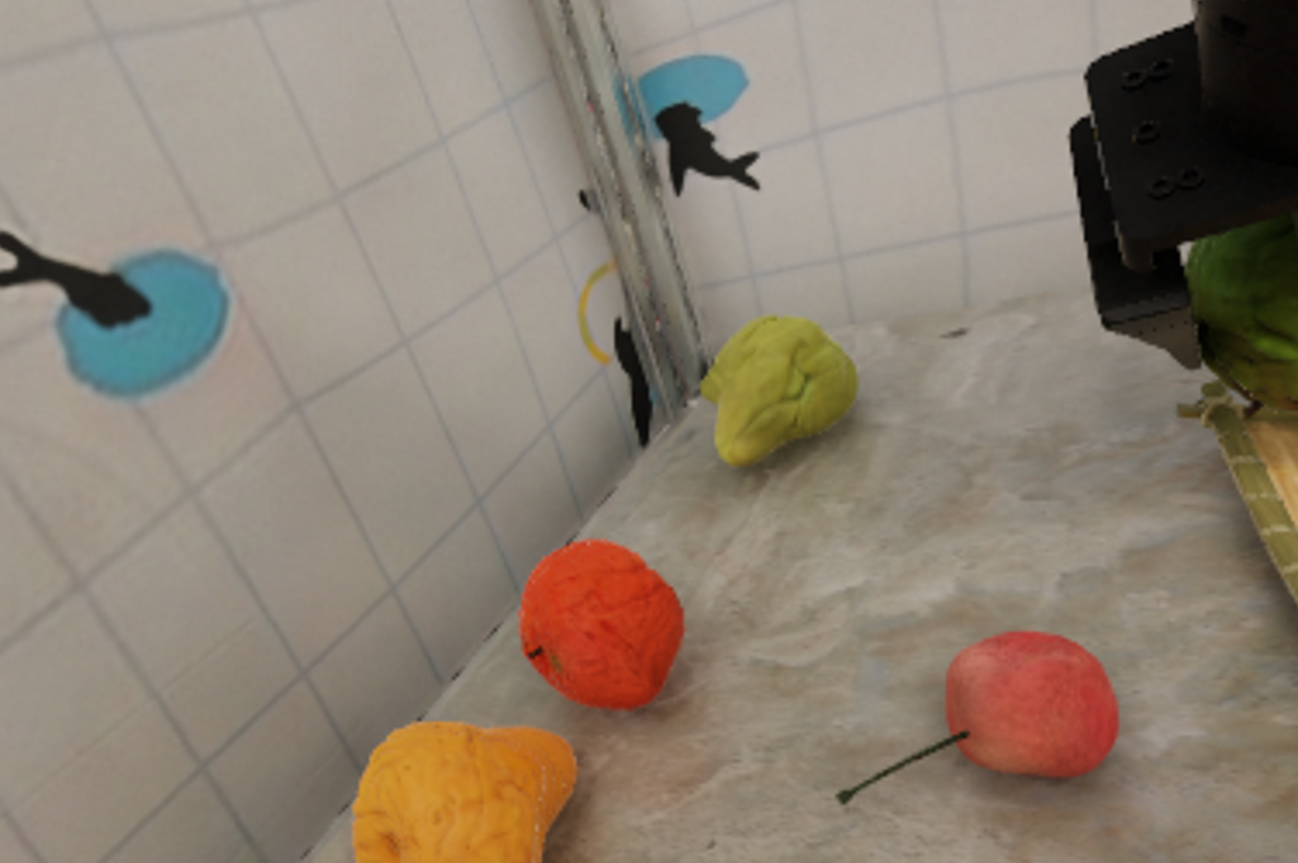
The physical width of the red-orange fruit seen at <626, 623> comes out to 6.2 cm.
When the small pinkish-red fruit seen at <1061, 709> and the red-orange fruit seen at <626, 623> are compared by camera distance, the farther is the red-orange fruit.
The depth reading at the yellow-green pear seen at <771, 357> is 50.8 cm.
